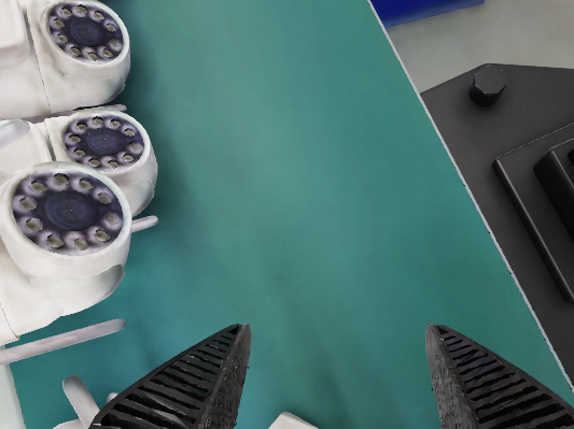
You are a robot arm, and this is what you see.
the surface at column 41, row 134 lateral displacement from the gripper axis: Left: 18.7 centimetres
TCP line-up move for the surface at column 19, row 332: Left: 15.4 centimetres, then down: 5.2 centimetres
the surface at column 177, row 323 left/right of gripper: Left
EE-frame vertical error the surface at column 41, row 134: Up: 1.0 centimetres
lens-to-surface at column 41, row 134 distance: 30.9 centimetres
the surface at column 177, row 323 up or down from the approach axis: Down
